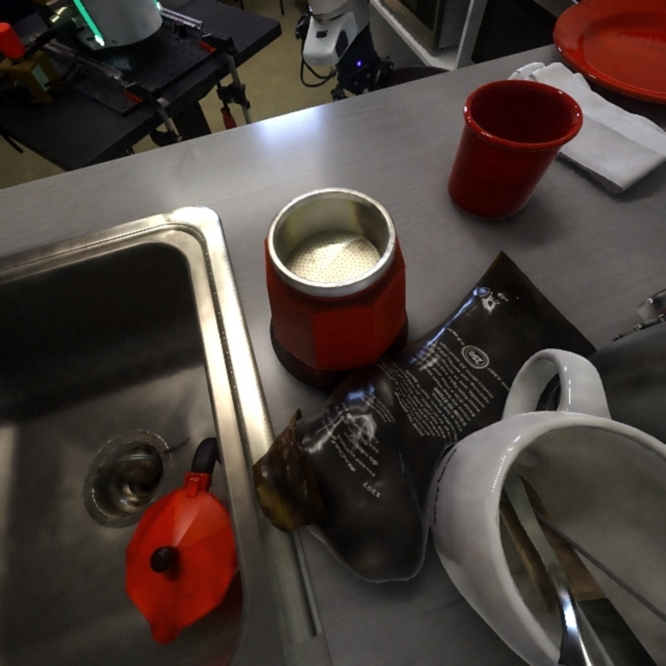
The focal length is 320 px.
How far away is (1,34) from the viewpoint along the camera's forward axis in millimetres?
578

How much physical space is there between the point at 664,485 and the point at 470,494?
87 mm

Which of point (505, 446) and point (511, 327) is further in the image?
point (511, 327)

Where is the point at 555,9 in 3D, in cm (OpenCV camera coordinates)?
(52.2, -75.8, 75.2)

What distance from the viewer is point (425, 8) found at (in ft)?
3.730

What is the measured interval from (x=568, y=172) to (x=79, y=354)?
648 millimetres

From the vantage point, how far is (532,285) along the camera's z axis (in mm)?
234

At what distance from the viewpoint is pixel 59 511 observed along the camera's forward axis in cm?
39.2

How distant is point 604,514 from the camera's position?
17.5 centimetres

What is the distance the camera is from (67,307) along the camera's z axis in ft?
1.218

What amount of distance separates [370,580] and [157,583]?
214 millimetres

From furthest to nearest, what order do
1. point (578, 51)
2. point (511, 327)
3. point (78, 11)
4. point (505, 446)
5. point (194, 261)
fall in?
1. point (78, 11)
2. point (578, 51)
3. point (194, 261)
4. point (511, 327)
5. point (505, 446)

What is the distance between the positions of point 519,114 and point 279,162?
0.248 metres

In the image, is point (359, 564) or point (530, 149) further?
point (530, 149)

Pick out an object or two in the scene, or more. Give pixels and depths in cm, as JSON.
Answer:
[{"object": "thin dark rod", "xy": [626, 588], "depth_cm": 12.6}, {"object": "utensils", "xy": [577, 656], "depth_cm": 9.8}, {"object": "red container", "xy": [306, 335], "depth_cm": 19.4}, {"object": "red moka pot", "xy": [186, 568], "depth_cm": 27.3}, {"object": "red mug", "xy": [500, 152], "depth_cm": 25.8}]

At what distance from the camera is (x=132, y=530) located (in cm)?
38.2

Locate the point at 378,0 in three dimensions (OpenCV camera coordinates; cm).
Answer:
(19.9, -146.3, 141.0)

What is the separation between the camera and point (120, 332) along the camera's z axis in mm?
443
